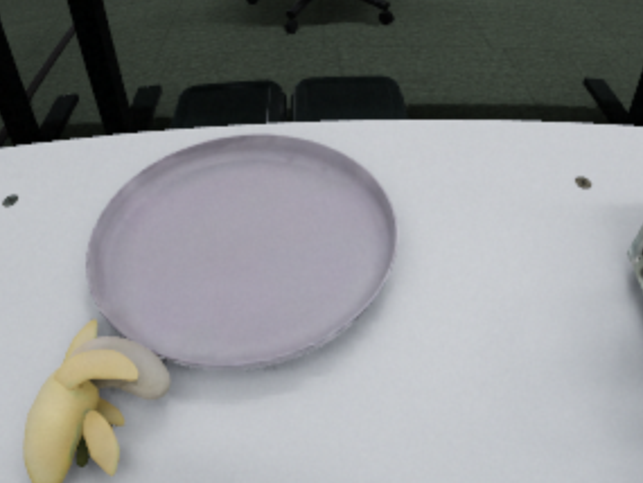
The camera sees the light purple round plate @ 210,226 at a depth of 50 cm.
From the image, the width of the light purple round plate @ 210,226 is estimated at 27 cm.
